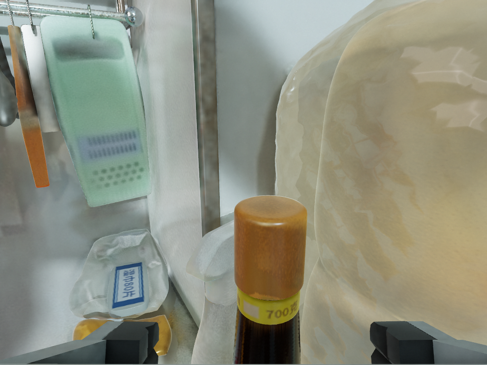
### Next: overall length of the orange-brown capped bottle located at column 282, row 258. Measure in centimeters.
4.6

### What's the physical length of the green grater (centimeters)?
25.9

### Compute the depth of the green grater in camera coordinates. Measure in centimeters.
41.7

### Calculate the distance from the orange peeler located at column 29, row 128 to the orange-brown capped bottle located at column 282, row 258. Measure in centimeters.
40.9

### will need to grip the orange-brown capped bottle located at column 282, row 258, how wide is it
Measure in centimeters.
3.1

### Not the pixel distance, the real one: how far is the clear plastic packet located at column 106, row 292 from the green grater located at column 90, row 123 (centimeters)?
25.6

